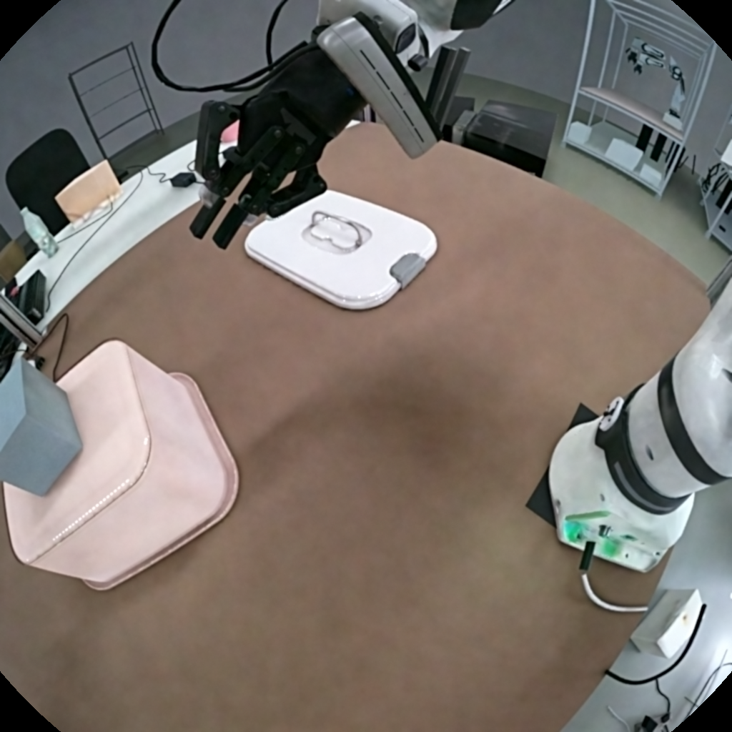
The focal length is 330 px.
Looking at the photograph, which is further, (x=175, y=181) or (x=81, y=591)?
(x=175, y=181)

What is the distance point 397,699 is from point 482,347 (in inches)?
17.87

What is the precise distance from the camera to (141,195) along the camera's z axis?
0.82 m

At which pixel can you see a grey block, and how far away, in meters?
[42,417], 0.191 meters

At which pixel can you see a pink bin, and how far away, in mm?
[149, 461], 235 mm

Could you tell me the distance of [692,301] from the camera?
46.6 cm

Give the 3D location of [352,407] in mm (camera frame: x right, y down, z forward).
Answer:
(-16, 50, 400)

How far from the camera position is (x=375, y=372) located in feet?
1.39

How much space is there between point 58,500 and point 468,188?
885 mm

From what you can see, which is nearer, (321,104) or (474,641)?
(321,104)

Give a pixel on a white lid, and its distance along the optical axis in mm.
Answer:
(358, 271), 494 mm

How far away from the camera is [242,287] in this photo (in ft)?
1.71

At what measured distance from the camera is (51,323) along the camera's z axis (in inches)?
21.20

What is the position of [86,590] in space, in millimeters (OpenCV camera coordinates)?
(-400, 321, 266)

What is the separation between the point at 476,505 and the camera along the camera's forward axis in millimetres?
330

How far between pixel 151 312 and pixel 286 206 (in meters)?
0.42

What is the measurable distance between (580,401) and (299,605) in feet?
1.41

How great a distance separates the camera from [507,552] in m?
0.30

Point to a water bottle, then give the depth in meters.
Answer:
[41, 234], 0.652 meters

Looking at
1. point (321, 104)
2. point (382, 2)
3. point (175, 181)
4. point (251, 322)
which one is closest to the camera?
point (382, 2)

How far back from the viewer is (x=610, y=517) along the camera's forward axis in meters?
0.23
